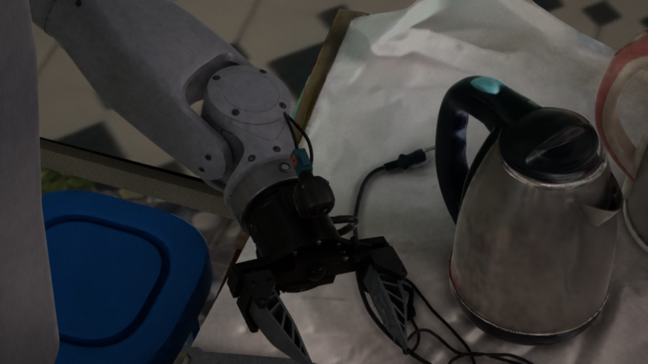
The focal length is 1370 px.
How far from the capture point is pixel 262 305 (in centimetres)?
106.7

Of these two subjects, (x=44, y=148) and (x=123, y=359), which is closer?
(x=123, y=359)

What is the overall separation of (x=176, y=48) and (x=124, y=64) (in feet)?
0.16

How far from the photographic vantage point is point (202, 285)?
1841 mm

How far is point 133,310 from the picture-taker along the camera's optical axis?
5.905 ft

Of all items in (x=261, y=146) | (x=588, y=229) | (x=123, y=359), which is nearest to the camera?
(x=261, y=146)

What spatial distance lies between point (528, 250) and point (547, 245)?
0.02m

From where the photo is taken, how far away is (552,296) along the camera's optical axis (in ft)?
4.39

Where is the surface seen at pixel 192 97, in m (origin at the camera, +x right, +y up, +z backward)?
(-0.121, 0.078, -1.255)

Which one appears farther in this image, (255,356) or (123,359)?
(123,359)

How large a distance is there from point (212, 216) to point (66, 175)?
0.928ft

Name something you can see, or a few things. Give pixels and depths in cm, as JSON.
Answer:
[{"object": "black power cord", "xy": [417, 160], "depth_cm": 156.0}, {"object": "steel kettle", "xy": [507, 233], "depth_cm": 130.7}]

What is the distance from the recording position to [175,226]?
1901 millimetres

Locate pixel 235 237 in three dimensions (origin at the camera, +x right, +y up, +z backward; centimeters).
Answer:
(-15.4, -9.6, -236.4)

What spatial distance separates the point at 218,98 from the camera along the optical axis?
46.36 inches

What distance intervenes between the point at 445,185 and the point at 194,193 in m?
0.99

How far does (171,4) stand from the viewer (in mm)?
1233

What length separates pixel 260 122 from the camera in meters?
1.17
